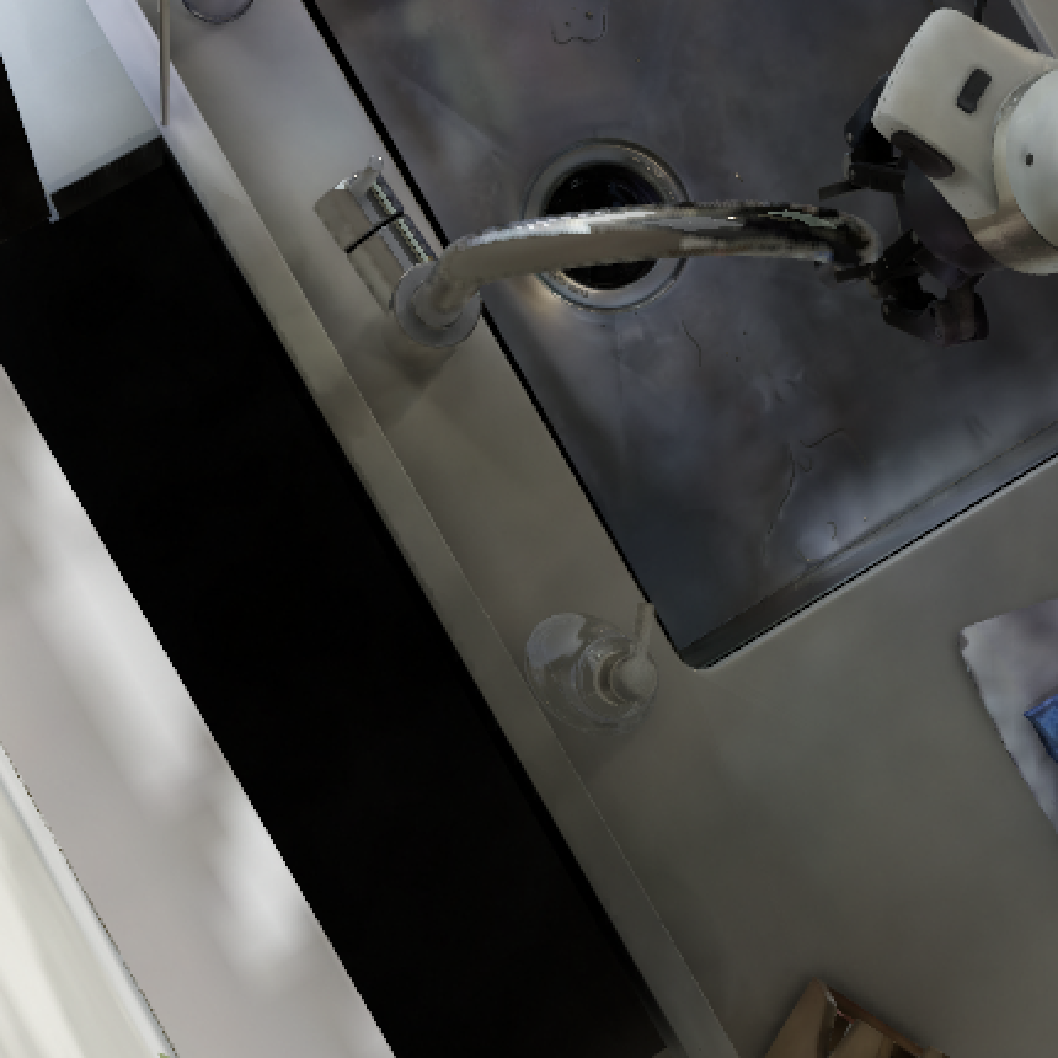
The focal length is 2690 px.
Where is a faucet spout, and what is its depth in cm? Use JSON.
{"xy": [815, 237], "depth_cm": 135.9}
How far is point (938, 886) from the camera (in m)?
1.70
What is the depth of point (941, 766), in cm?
171.0
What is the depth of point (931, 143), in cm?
119.2
